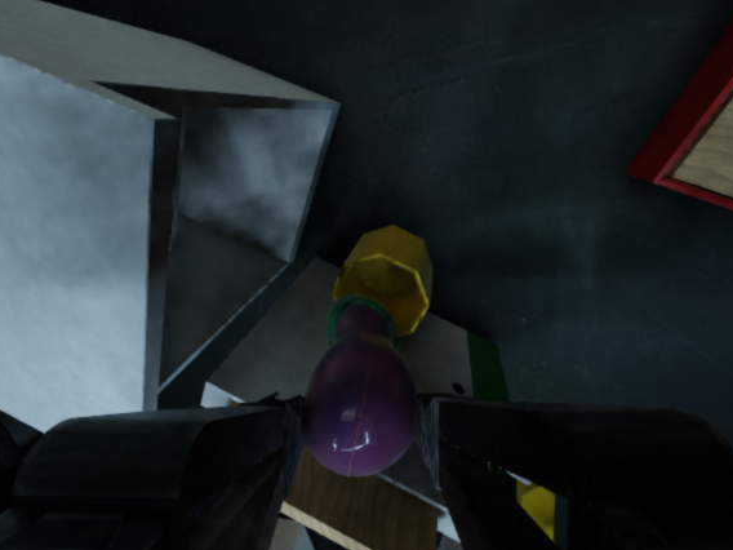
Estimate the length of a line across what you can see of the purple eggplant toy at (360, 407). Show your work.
Actual size ≈ 6.1 cm
Edge pixels: (342, 474), (388, 312)
Size in the image = √((388 − 342)² + (474 − 312)²) = 168 px
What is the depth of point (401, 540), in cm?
11.3
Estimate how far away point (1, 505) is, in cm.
45.6
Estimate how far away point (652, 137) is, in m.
0.168
